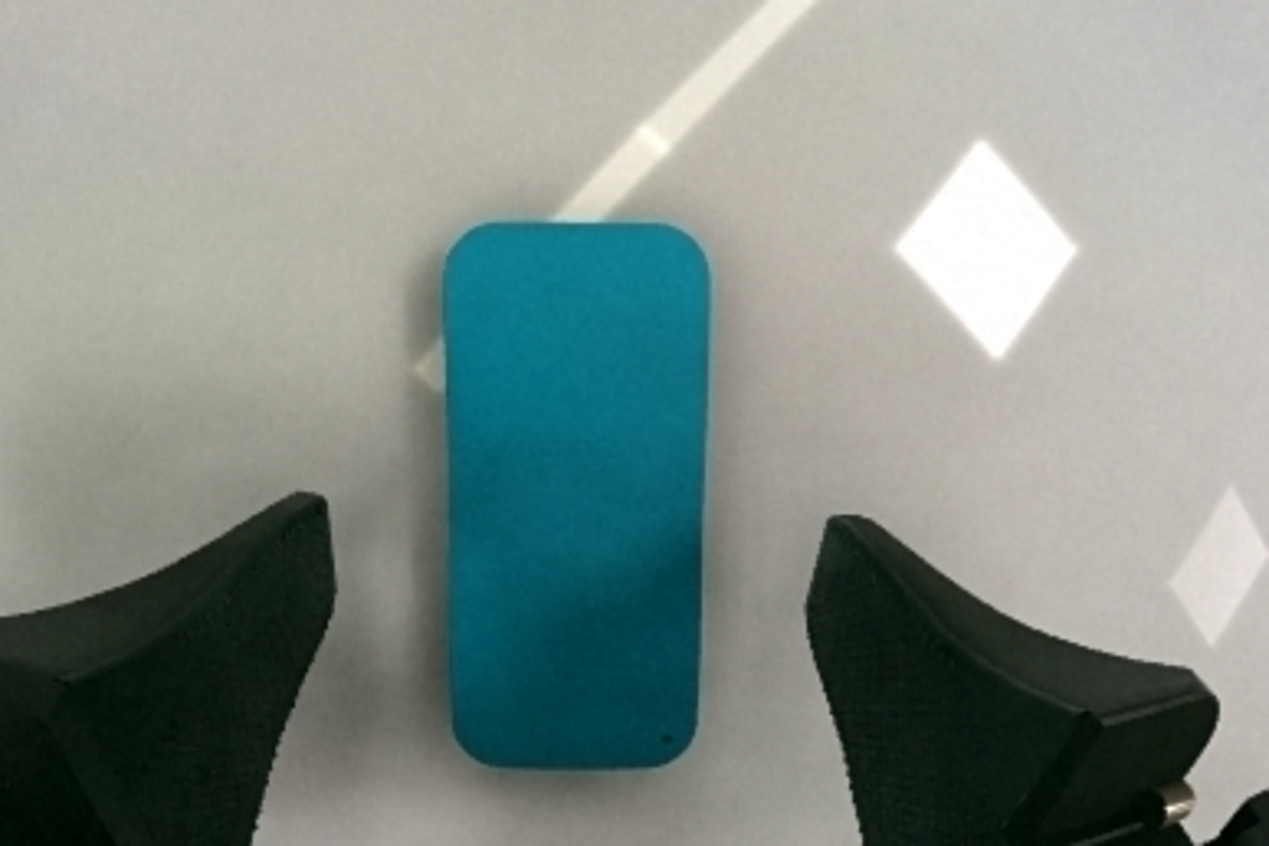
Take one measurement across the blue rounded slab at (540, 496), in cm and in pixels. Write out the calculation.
True size ≈ 4.7 cm
Edges: (449, 496), (704, 496)
Apparent size = 704 - 449 = 255 px
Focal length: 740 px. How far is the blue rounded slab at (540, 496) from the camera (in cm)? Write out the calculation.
Distance from the camera = focal length * true size / apparent size = 740 * 4.7 / 255 = 13.6 cm
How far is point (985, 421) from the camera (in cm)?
15.0
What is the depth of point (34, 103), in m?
0.148
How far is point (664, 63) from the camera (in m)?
0.150
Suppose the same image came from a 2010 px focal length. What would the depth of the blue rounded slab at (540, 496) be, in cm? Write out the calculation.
Distance from the camera = focal length * true size / apparent size = 2010 * 4.7 / 255 = 37.0 cm
